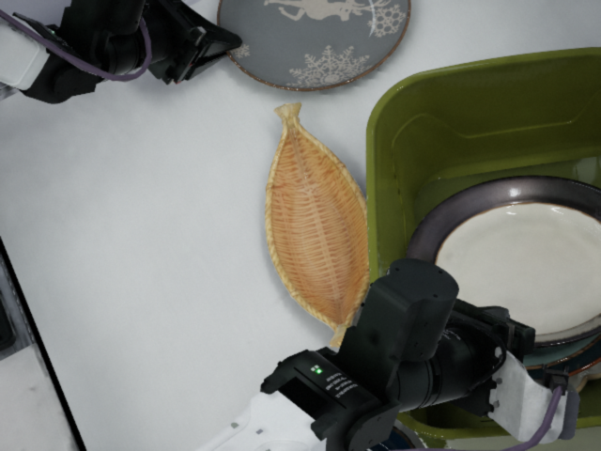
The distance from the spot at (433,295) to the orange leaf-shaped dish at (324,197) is 0.51m.
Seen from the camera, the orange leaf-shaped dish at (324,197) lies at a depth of 1.75m.
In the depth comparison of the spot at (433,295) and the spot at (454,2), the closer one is the spot at (433,295).
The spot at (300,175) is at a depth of 1.76m.
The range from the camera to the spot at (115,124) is 1.87m.
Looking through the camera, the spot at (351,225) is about 1.73m away.
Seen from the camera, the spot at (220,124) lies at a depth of 1.84m.
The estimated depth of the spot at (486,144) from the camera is 1.69m.
